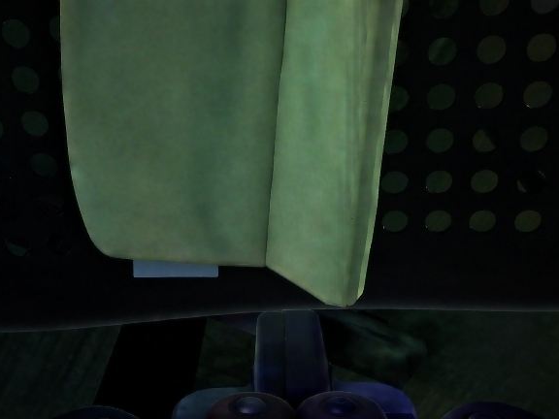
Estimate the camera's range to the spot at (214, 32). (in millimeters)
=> 326 millimeters
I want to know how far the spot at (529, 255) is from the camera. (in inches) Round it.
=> 15 inches
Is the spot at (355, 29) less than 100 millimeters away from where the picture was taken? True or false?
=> false
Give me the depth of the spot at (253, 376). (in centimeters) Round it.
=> 12 centimeters
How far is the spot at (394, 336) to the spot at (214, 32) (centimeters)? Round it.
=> 58 centimeters
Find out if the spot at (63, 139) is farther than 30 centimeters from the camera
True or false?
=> true
